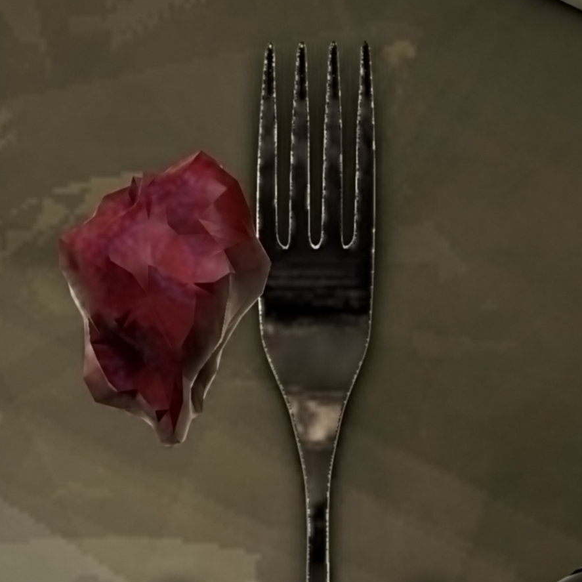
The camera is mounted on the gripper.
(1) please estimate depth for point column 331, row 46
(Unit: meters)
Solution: Maybe 0.136m.
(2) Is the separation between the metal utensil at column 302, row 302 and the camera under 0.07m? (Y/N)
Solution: N
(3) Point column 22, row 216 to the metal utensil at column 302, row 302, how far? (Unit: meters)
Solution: About 0.055m apart.
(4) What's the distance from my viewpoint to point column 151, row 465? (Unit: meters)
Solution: I'd say 0.160m.
